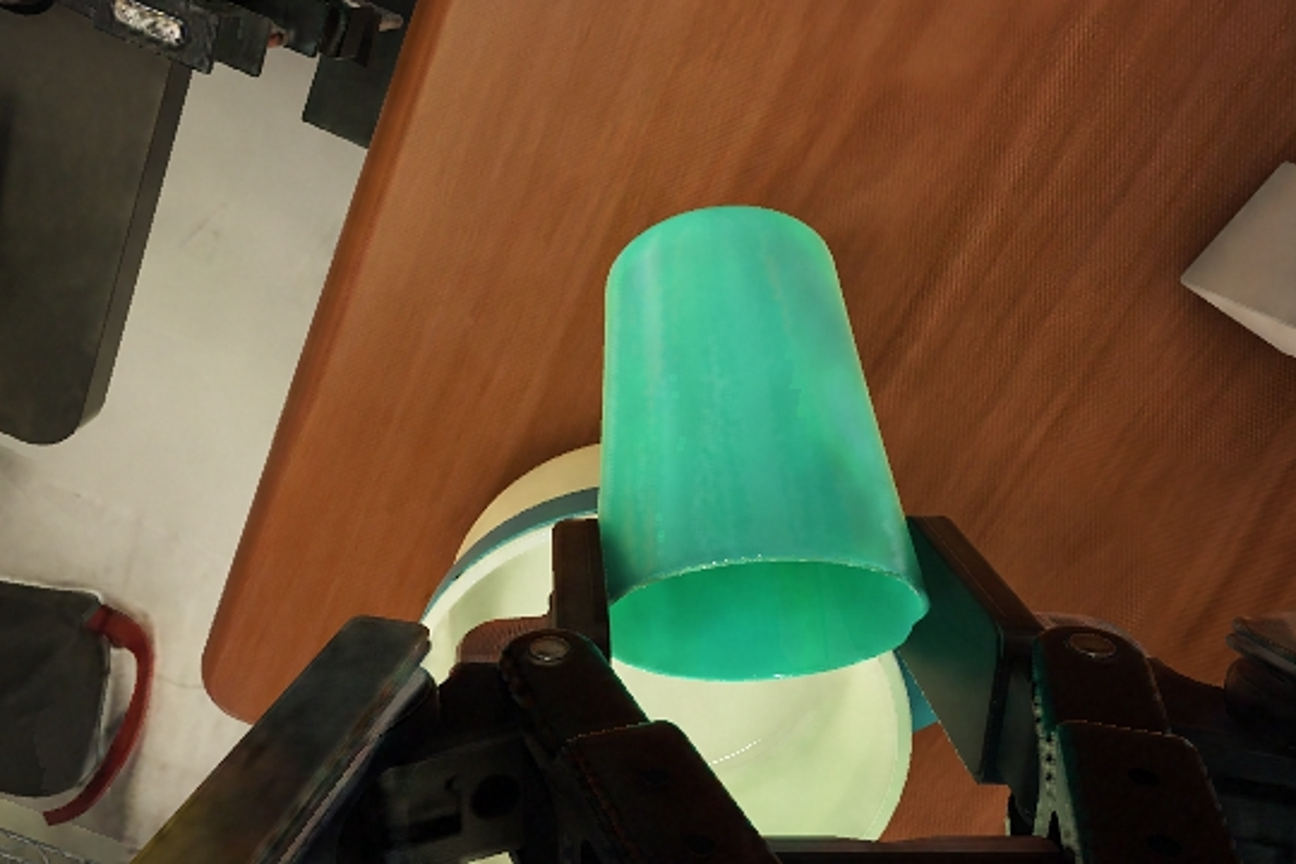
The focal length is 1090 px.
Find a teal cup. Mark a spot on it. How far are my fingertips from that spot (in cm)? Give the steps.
Where the fingertips would meet: at (743, 567), depth ≈ 17.0 cm
Teal cup: at (802, 524), depth ≈ 14.1 cm
Forward = object depth − fingertip depth = 14.1 − 17.0 = -2.9 cm
Right of the fingertips ≈ 0.2 cm
Down from the fingertips ≈ -0.9 cm
Distance = √(forward² + right² + down²) = √((-2.9)² + 0.2² + (-0.9)²) = 3.0 cm
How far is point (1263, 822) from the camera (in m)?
0.11
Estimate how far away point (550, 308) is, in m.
0.29
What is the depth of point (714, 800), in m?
0.09
